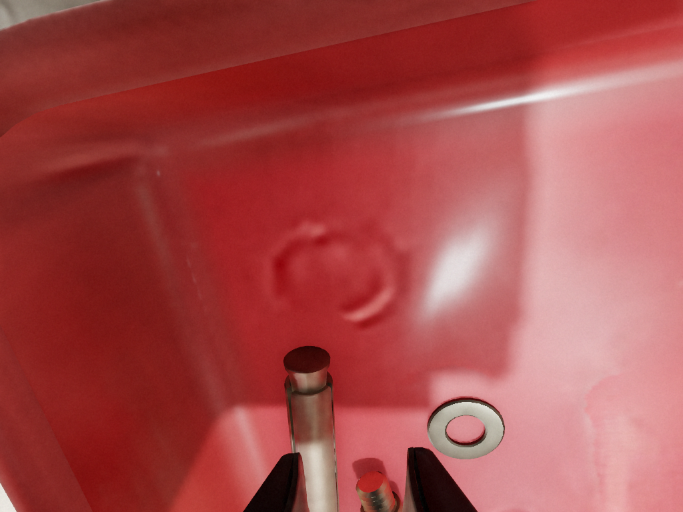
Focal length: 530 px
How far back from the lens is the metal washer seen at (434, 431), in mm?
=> Roughly 117 mm.
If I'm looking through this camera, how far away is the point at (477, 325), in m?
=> Roughly 0.107 m.
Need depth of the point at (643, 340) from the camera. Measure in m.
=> Roughly 0.105 m.
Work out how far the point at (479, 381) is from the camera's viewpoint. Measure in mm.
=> Roughly 112 mm.
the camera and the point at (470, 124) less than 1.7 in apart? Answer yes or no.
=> No.
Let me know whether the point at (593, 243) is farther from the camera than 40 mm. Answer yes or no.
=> Yes.
